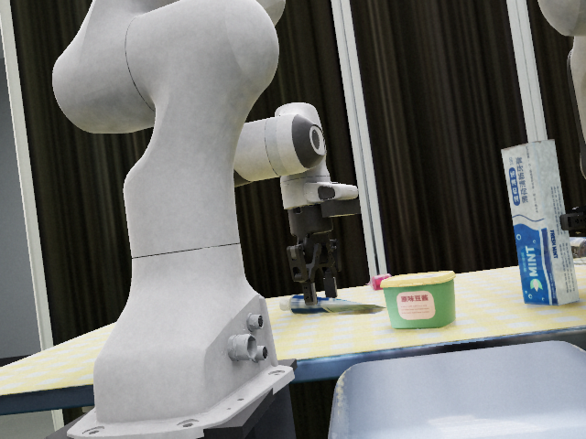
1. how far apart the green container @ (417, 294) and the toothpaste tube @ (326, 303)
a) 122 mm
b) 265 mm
b) 265 mm
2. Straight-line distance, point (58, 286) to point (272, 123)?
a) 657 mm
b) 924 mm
b) 924 mm
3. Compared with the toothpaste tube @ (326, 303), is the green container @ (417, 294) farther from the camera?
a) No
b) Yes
a) No
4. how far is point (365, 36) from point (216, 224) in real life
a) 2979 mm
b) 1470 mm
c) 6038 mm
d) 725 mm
b) 1470 mm
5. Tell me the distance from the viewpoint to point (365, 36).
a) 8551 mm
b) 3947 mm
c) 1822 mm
c) 1822 mm
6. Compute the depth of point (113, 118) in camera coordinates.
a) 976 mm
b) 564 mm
b) 564 mm
